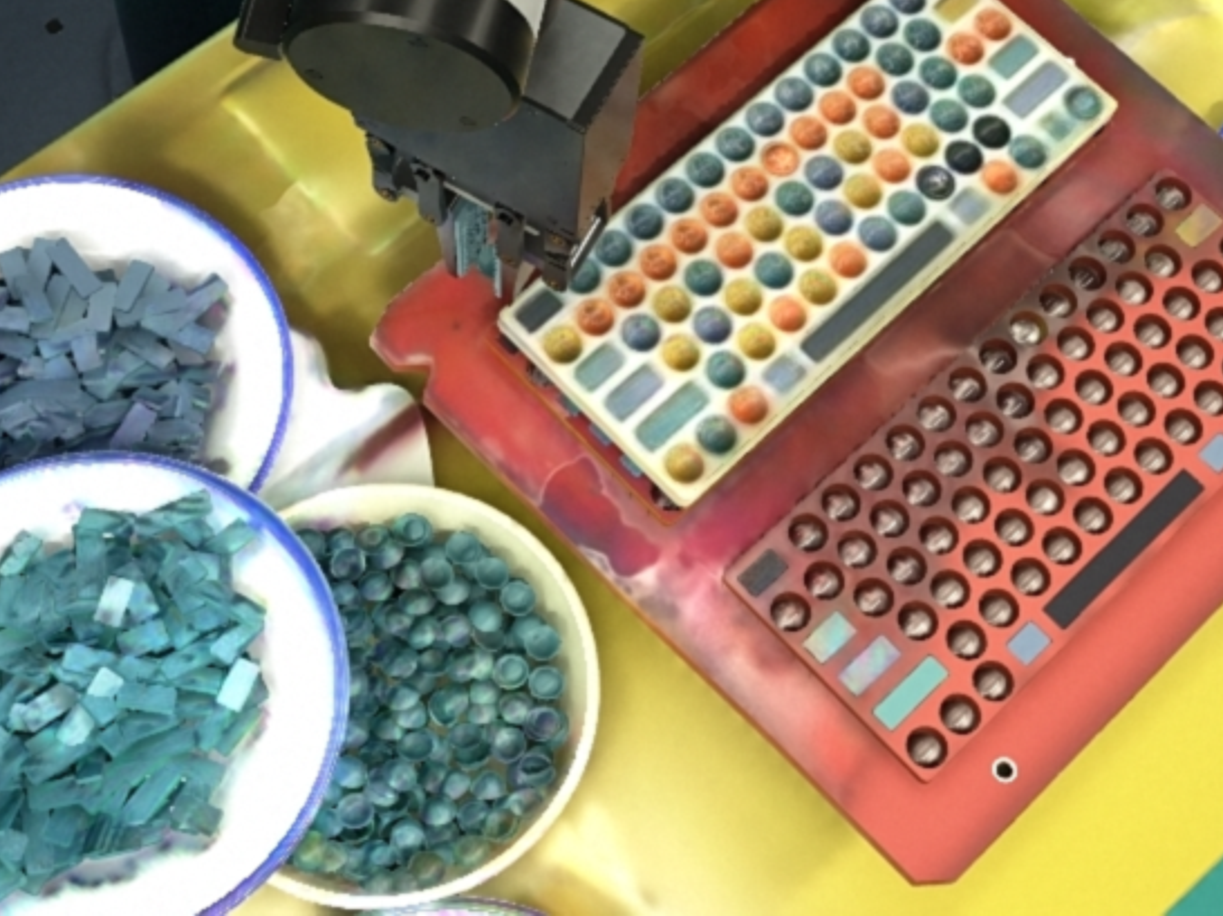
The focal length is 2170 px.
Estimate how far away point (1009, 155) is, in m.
0.978
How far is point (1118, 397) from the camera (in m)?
0.939
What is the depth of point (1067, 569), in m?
0.905
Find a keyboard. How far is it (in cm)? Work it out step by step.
Pixel: (910, 108)
Opposite edges: (723, 123), (897, 313)
Apparent size = sqrt((897 - 723)^2 + (313 - 123)^2) = 258 px
Physical size: about 11.6 cm
Depth = focal length * physical size / apparent size = 2170 * 11.6 / 258 = 97.6 cm
